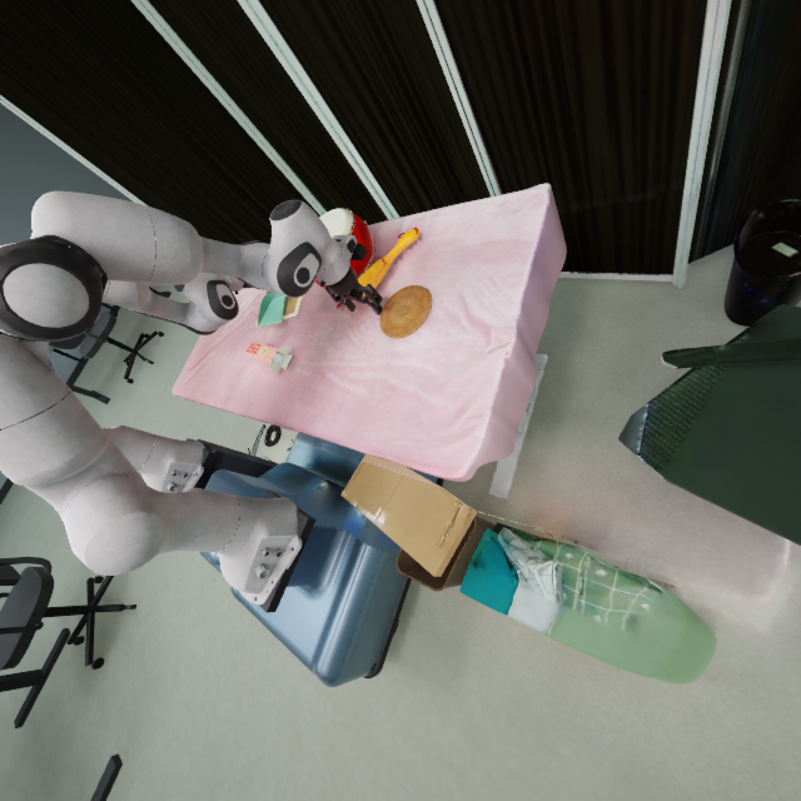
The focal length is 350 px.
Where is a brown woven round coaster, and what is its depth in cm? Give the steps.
Location: (399, 313)
Edge pixels: (384, 332), (427, 289)
Size in the image = √((427 − 384)² + (332 − 289)²) = 61 px
Physical size ≈ 15.3 cm
Depth = focal length × physical size ÷ size in the image = 350 × 15.3 ÷ 61 = 87.8 cm
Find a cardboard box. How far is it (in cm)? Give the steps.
Location: (392, 499)
Edge pixels: (389, 536), (427, 479)
Size in the image = √((427 − 389)² + (536 − 479)²) = 69 px
Physical size ≈ 19.6 cm
Depth = focal length × physical size ÷ size in the image = 350 × 19.6 ÷ 69 = 99.4 cm
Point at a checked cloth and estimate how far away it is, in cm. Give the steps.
Location: (591, 615)
Edge pixels: (597, 659), (635, 574)
Size in the image = √((635 − 597)² + (659 − 574)²) = 93 px
Physical size ≈ 20.5 cm
Depth = focal length × physical size ÷ size in the image = 350 × 20.5 ÷ 93 = 77.2 cm
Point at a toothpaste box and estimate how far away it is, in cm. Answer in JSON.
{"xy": [254, 353], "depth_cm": 112.9}
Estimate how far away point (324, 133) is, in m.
1.386
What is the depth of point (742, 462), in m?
0.676
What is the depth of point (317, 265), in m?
0.716
